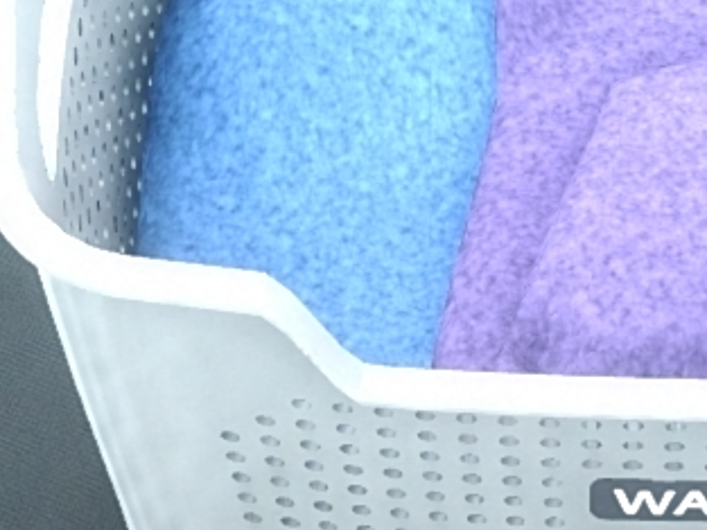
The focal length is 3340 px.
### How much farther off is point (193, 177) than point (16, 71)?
around 13.1 cm

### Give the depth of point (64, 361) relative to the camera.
around 100.3 cm

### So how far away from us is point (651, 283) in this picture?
around 88.7 cm

